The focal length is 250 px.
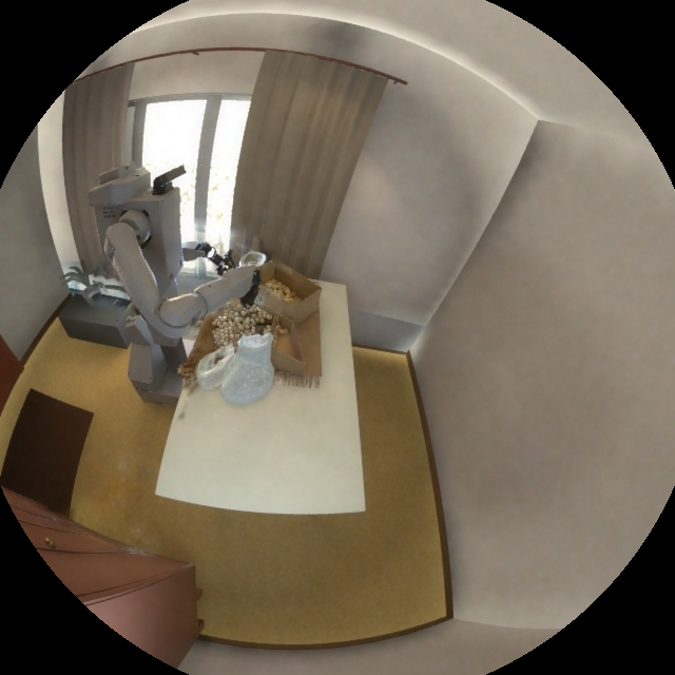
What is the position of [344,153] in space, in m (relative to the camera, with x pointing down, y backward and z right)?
(-1.039, -1.174, 0.039)

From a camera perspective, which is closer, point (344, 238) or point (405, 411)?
point (344, 238)

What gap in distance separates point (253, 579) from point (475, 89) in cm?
323.9

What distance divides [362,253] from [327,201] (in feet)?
1.645

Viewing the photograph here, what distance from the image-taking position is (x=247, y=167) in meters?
1.171

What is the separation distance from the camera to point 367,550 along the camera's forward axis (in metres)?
1.247

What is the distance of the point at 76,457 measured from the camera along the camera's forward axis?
970 mm

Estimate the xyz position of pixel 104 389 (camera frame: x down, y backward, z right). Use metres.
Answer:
(0.420, -1.406, -1.872)

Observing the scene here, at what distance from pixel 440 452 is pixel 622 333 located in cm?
151.7

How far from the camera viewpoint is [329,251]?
5.773ft

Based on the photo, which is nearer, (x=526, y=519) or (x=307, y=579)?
(x=526, y=519)

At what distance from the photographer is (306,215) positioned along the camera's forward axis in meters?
1.451

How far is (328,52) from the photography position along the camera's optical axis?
2.486ft

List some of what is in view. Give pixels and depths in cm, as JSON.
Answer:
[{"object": "brown fringed cloth", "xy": [306, 341], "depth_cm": 133.6}, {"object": "bluish plastic bag", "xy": [254, 352], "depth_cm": 98.0}, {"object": "brown cardboard box", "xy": [305, 308], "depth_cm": 136.8}, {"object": "clear plastic bag", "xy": [207, 380], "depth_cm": 91.9}]

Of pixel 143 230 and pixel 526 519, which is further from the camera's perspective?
pixel 526 519

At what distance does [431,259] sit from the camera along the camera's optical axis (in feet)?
5.929

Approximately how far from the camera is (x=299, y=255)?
5.487 ft

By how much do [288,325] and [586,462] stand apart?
1618mm
